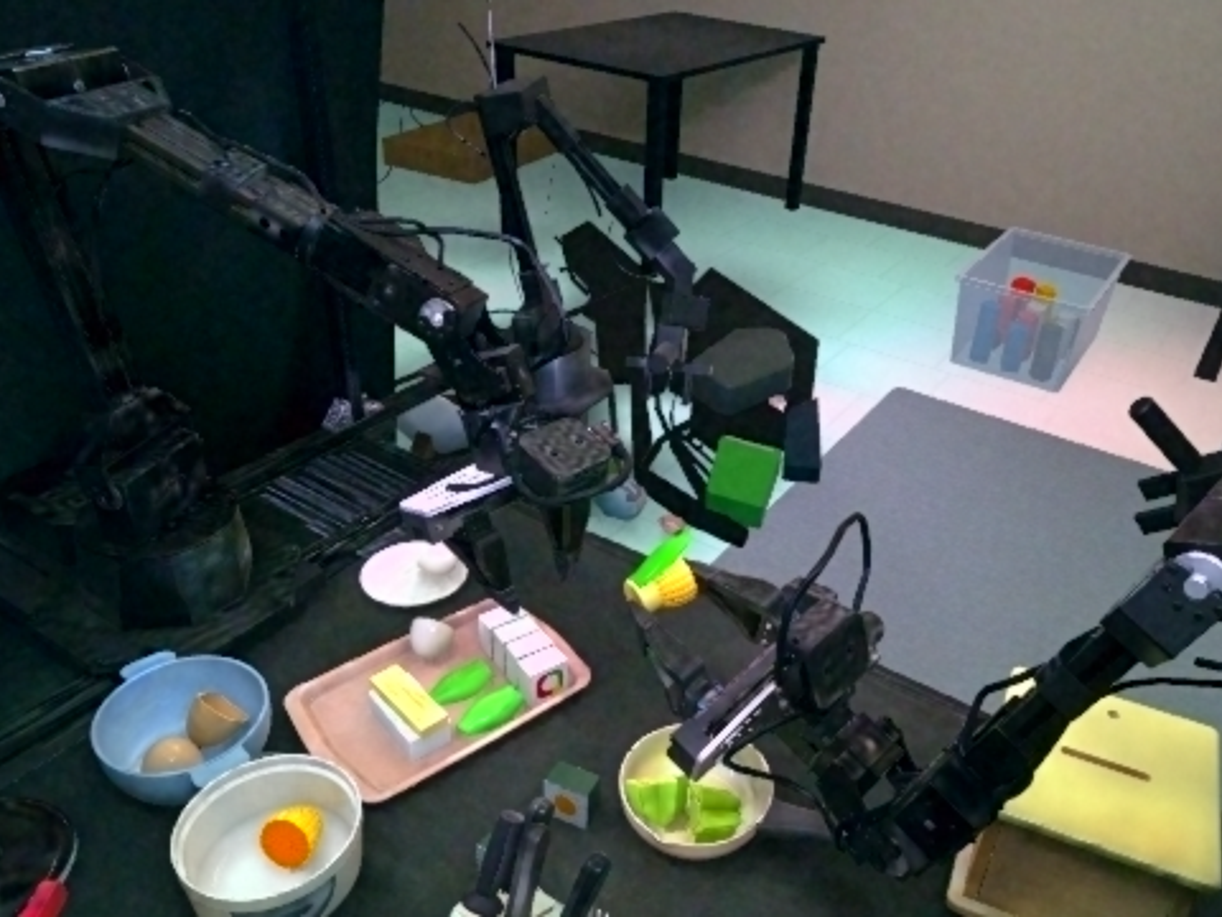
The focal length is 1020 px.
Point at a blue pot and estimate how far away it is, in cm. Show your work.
Location: (126, 739)
Edge pixels: (92, 728), (269, 728)
Apparent size = 269 - 92 = 177 px
True size ≈ 12.3 cm
Distance = focal length · true size / apparent size = 1020 · 12.3 / 177 = 70.9 cm
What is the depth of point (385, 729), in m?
0.823
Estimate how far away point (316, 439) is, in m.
1.162
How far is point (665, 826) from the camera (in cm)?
76.5
